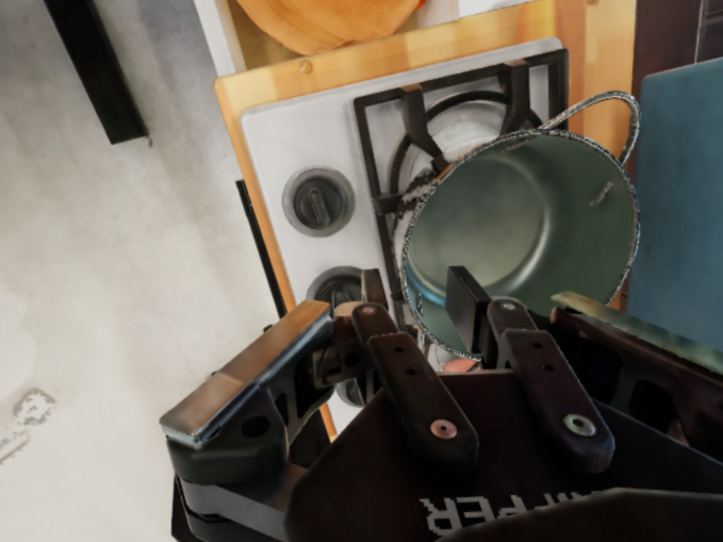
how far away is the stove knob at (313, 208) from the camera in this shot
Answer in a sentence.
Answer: I'd say 10 inches.
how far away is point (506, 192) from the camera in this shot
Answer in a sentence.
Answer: I'd say 10 inches.
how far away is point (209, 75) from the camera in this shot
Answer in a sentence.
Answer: I'd say 29 inches.
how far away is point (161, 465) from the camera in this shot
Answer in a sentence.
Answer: I'd say 42 inches.
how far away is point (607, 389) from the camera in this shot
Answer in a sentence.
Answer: I'd say 5 inches.
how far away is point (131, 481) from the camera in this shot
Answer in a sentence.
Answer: I'd say 43 inches.
